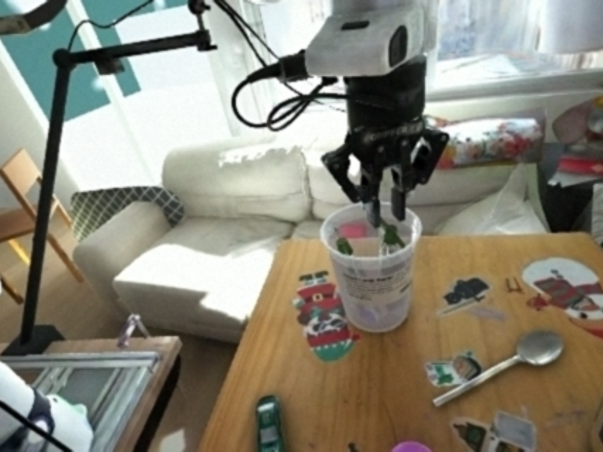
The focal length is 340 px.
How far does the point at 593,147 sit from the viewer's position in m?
1.37

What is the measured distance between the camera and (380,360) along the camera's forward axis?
0.41m

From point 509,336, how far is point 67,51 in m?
0.98

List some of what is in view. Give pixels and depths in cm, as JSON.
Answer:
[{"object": "silver spoon", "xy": [538, 352], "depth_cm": 38.1}, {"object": "flowered pillow", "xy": [490, 137], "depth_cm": 135.1}, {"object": "dark green toy car", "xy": [266, 408], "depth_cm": 37.1}]

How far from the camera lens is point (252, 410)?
391 mm

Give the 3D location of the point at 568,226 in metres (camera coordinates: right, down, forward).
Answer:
(1.149, 0.003, 1.455)

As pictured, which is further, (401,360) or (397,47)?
(401,360)

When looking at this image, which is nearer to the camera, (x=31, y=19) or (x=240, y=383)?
(x=31, y=19)

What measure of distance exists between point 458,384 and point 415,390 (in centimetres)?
4.6

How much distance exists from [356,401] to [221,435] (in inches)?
5.94

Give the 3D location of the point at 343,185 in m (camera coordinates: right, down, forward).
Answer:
(0.044, -0.041, 0.354)

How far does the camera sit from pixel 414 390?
375 millimetres

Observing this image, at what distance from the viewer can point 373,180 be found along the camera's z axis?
0.36 meters

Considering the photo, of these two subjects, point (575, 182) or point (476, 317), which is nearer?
point (476, 317)

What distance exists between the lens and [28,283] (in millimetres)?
840

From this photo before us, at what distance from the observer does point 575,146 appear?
1.45 m

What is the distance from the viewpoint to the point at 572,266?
47.7 cm

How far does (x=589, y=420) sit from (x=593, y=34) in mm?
1295
